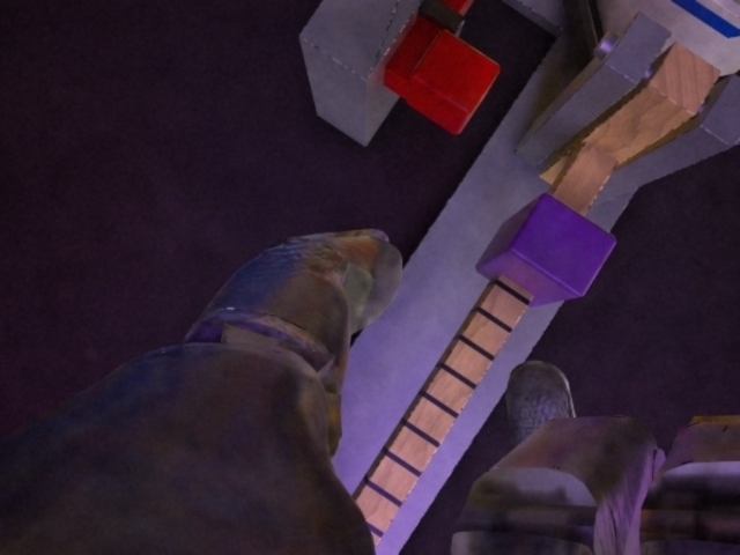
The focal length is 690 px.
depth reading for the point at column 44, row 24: 282 millimetres
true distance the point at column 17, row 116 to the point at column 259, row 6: 109 millimetres
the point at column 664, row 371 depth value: 280 millimetres
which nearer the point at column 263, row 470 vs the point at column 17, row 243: the point at column 263, row 470
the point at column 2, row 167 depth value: 280 millimetres
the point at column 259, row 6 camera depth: 283 millimetres
